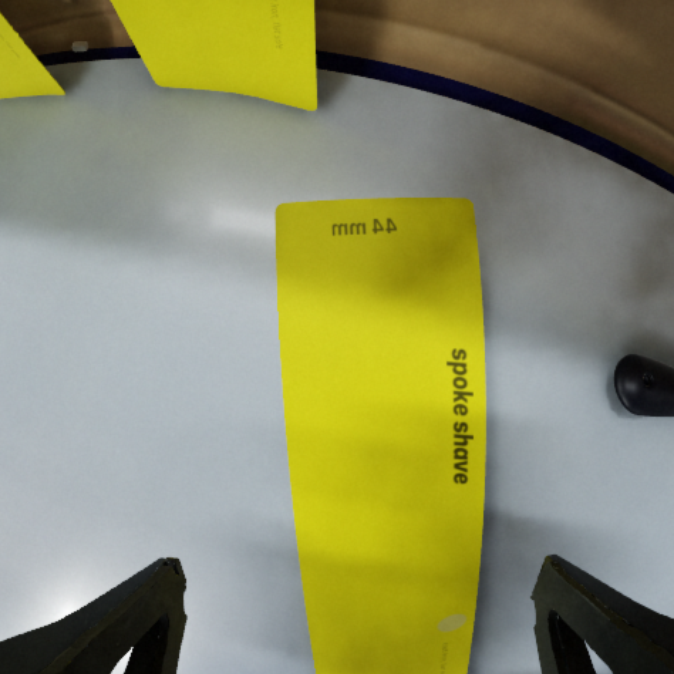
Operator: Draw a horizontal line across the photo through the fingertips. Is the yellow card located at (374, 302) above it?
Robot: yes
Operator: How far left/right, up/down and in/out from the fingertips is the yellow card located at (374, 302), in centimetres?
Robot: 0.6 to the right, then 5.1 up, then 8.1 forward
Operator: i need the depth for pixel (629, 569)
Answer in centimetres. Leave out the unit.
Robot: 15.6
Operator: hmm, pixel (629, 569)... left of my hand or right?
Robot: right
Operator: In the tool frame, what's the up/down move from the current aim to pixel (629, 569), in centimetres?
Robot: 8.1 down
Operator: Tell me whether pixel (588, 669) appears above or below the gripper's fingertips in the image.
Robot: below
